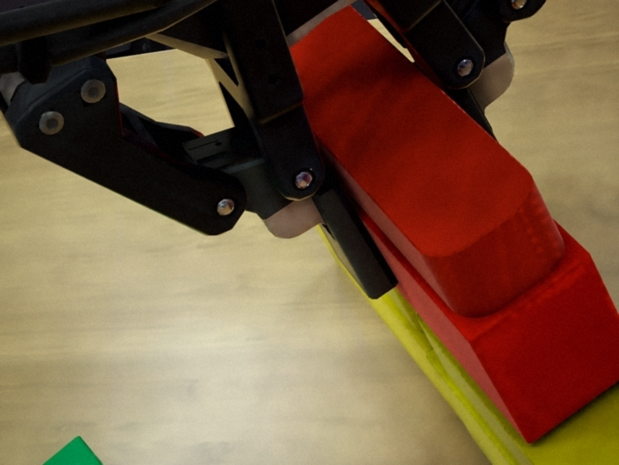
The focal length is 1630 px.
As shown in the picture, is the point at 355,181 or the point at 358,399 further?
the point at 358,399

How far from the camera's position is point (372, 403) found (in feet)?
1.547

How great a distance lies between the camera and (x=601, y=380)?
0.360 metres

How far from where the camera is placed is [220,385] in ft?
1.648

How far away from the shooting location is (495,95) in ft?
1.249

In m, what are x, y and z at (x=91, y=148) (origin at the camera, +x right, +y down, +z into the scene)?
(-0.045, -0.017, 0.337)

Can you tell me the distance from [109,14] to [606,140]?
0.918 feet

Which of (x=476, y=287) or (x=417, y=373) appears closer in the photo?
(x=476, y=287)

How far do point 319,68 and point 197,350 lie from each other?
0.157m

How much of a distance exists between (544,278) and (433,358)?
0.086m

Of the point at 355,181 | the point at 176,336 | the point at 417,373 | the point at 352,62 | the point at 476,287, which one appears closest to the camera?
the point at 476,287

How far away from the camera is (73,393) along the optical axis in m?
0.528

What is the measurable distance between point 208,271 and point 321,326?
56mm

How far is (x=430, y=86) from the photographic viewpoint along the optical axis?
36.4 centimetres

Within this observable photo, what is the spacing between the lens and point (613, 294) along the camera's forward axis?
46.2cm

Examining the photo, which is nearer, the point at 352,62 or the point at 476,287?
the point at 476,287

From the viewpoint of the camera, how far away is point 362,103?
370 mm

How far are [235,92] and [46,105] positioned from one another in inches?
1.79

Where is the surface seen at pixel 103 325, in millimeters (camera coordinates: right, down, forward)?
(-69, 31, 545)

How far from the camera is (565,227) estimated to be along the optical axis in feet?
1.601

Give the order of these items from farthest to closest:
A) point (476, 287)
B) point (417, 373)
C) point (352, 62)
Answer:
point (417, 373)
point (352, 62)
point (476, 287)

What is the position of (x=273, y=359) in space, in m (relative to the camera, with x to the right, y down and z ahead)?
(-0.011, 0.039, 0.501)
